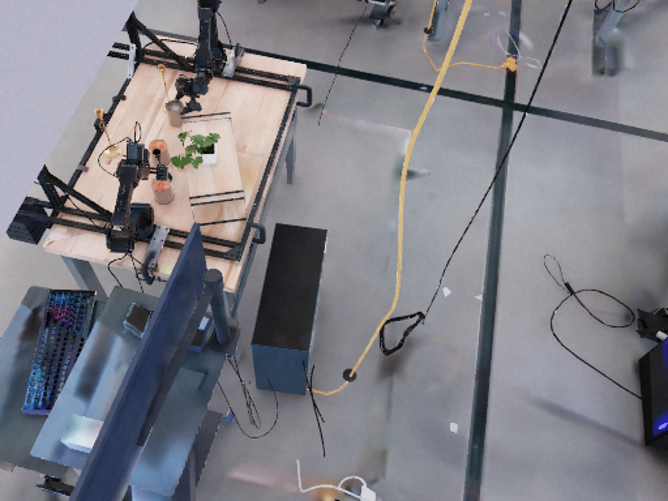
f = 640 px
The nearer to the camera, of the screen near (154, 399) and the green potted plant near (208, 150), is the screen.
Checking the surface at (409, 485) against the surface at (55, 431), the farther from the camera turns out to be the surface at (409, 485).
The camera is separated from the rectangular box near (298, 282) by 8.9 ft.
